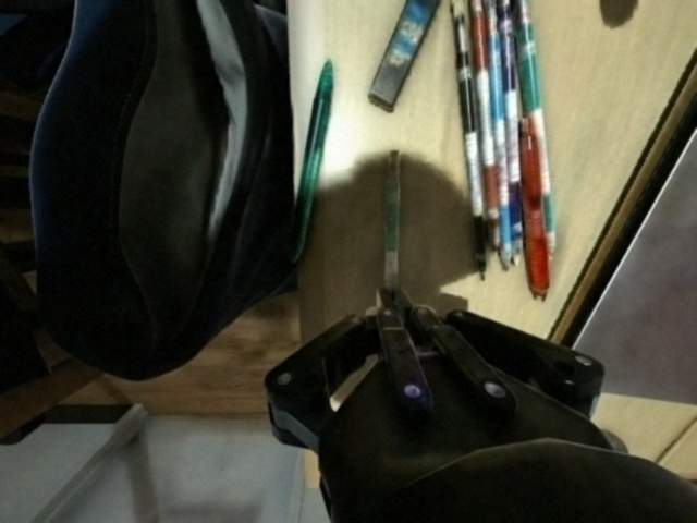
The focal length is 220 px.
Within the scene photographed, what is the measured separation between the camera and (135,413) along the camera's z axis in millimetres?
1130

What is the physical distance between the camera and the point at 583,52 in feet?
0.50

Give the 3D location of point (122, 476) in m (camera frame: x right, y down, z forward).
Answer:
(-0.977, 0.930, 0.950)

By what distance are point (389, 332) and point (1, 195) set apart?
286 mm

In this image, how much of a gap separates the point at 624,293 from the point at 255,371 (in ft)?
4.28

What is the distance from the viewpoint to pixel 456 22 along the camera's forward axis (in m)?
0.14

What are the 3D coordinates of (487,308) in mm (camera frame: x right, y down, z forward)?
(132, 45, 209)

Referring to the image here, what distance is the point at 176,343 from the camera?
0.491ft

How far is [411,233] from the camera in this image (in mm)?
186

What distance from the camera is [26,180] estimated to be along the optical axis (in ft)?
0.56

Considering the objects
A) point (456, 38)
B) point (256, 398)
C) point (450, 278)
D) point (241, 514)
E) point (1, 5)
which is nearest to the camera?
point (1, 5)

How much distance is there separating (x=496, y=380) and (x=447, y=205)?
0.14m

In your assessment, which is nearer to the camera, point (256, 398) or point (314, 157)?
point (314, 157)

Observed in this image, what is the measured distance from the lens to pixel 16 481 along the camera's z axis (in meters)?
0.86

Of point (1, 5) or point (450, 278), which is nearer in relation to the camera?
point (1, 5)

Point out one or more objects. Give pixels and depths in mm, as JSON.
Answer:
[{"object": "multicoloured pencil", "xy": [481, 96], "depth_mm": 152}, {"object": "teal-white pencil", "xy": [522, 40], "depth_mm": 144}, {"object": "small rectangular block", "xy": [420, 20], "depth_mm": 137}, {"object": "red pen", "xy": [533, 213], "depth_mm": 173}, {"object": "blue pencil", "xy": [493, 63], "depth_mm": 146}, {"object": "green pen", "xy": [291, 243], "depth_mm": 177}]

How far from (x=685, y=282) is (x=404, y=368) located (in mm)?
283

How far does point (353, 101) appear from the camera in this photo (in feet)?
0.51
